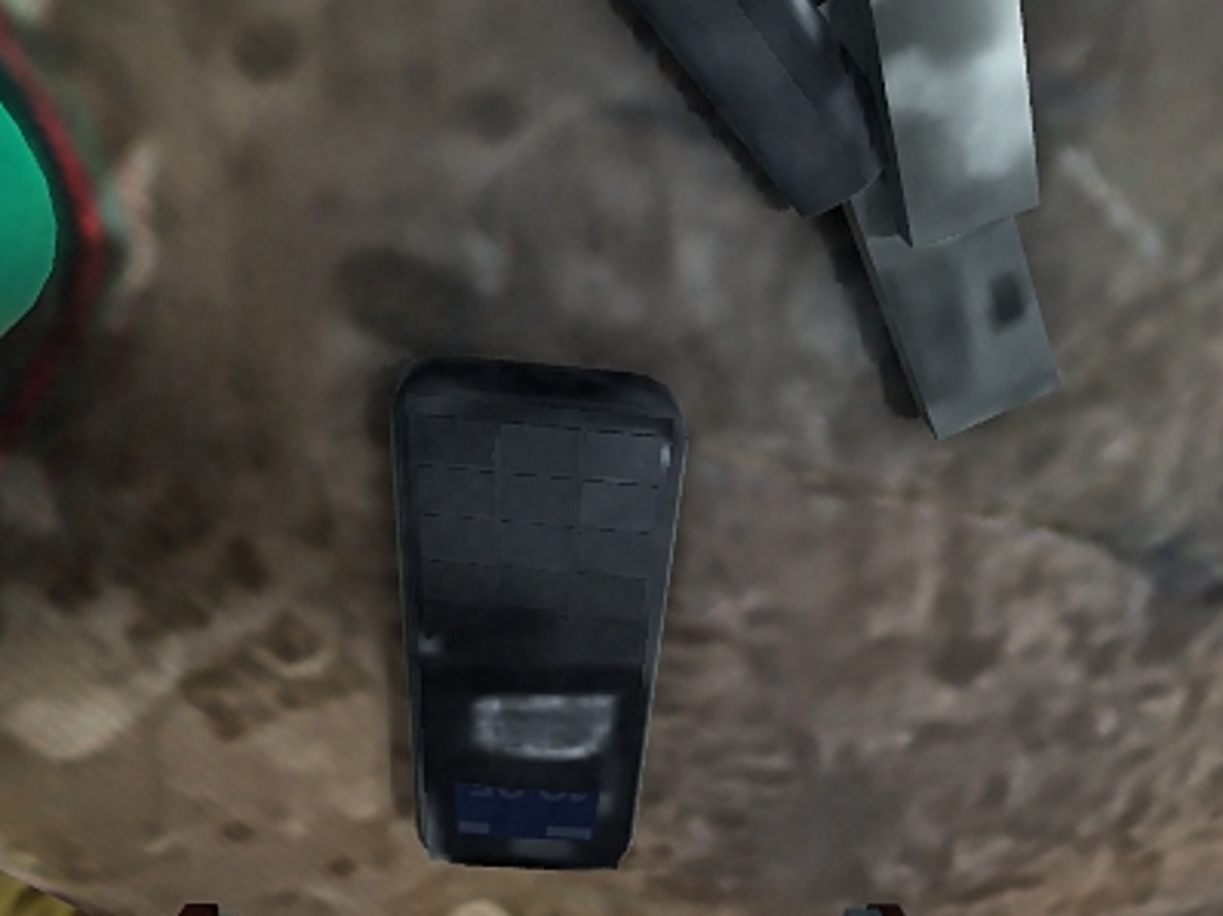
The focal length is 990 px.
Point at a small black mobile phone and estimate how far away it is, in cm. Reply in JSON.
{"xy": [505, 517], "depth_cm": 16.6}
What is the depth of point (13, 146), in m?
0.13
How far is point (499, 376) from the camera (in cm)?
15.5
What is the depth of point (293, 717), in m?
0.21
